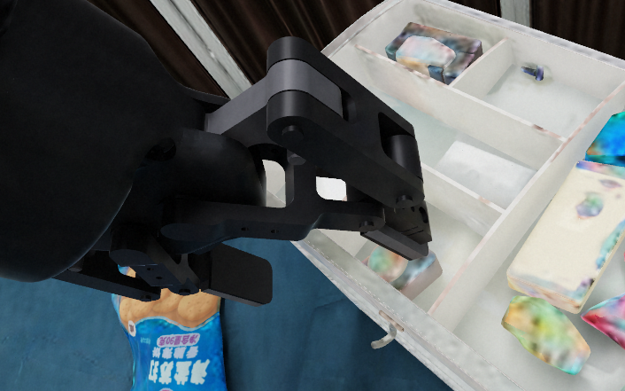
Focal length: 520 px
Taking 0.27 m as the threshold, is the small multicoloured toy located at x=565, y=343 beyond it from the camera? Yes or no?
no
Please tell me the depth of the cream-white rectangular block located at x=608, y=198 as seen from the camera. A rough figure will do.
0.20 m
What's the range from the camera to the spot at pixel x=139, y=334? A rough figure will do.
0.47 m
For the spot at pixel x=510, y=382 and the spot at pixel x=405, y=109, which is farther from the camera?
the spot at pixel x=405, y=109
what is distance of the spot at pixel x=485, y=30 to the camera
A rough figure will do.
0.25 m
